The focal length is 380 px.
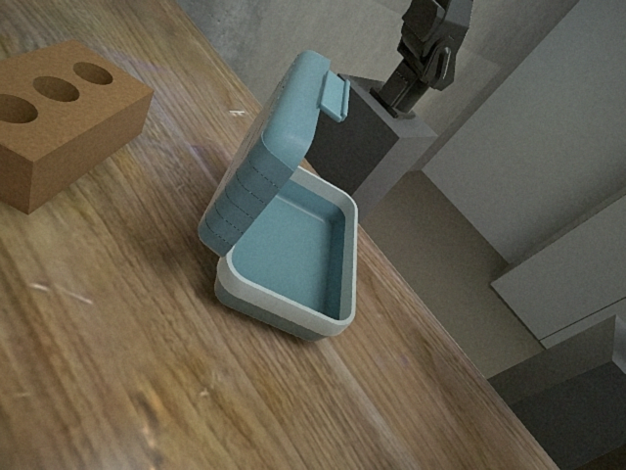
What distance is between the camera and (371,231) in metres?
2.011

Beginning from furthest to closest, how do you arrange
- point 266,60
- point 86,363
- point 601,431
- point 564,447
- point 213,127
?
point 266,60
point 564,447
point 601,431
point 213,127
point 86,363

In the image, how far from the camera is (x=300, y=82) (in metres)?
0.171

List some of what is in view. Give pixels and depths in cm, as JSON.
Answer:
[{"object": "brown brick", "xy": [109, 107], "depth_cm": 20.1}, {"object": "light blue hinged box", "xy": [307, 218], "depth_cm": 28.5}]

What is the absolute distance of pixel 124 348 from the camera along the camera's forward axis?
163mm

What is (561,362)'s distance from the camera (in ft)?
1.672

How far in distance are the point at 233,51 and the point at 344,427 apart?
1.031 m

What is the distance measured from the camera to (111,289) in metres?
0.176

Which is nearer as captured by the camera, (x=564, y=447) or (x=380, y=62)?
(x=564, y=447)

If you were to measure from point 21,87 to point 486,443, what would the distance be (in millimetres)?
322

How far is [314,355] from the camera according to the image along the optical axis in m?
0.212

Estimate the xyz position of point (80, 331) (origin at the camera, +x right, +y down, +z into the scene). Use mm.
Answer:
(-96, 40, 158)

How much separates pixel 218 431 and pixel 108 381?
0.049 meters

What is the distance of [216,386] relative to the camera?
0.568 ft

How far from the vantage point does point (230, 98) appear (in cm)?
34.6

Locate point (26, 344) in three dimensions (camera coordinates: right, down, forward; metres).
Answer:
(-0.109, 0.042, 0.145)

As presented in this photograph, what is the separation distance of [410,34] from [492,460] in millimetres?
499

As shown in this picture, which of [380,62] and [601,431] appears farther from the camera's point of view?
[380,62]
